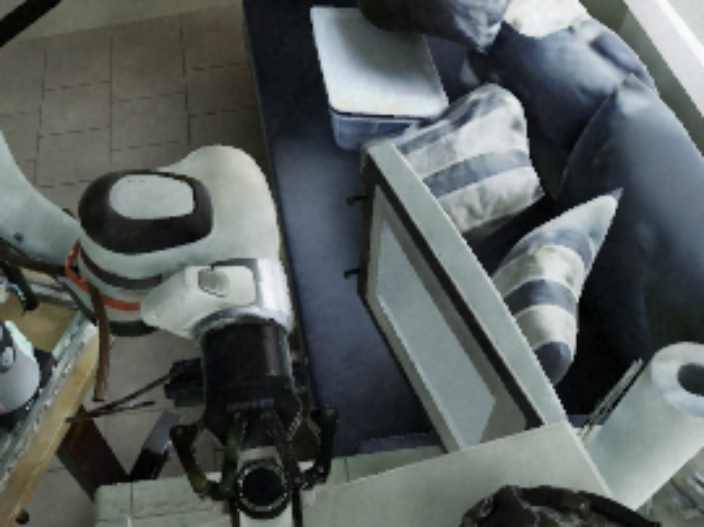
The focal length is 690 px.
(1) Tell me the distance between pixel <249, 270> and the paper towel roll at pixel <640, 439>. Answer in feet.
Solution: roughly 1.6ft
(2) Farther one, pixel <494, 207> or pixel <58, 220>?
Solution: pixel <494, 207>
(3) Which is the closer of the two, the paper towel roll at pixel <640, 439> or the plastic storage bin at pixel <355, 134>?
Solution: the paper towel roll
